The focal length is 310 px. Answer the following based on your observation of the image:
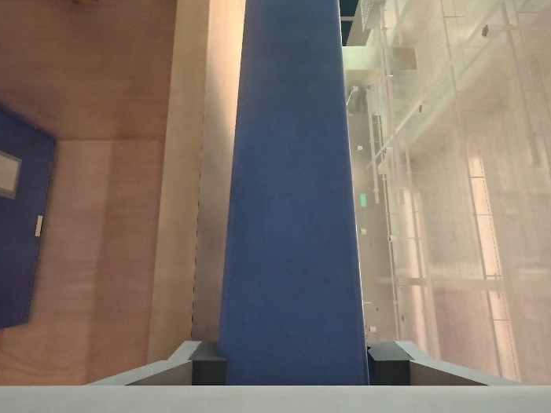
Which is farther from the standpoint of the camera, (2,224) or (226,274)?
(2,224)

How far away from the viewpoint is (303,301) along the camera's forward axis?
0.082 m

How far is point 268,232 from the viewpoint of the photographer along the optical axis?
8.9 cm

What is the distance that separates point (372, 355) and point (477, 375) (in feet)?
0.074

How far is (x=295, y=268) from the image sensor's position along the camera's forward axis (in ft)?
0.280

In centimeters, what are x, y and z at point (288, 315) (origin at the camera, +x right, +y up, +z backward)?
(0.3, -2.8, -8.1)

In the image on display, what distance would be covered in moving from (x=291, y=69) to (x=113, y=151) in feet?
1.833

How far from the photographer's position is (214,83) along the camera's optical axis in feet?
0.587

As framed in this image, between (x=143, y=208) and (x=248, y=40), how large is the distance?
0.495m

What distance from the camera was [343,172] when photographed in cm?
9.6

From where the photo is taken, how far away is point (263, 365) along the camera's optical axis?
3.03 inches

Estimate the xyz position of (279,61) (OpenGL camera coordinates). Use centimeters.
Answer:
(0.1, 5.2, -11.2)

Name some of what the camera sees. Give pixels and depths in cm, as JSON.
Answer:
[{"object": "blue folder", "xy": [300, 209], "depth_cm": 9.2}]

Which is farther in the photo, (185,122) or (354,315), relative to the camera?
(185,122)

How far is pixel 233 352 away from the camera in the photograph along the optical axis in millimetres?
78

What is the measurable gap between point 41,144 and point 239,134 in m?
0.589

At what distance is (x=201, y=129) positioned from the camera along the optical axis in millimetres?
152

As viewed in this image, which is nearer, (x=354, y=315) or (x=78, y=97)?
(x=354, y=315)
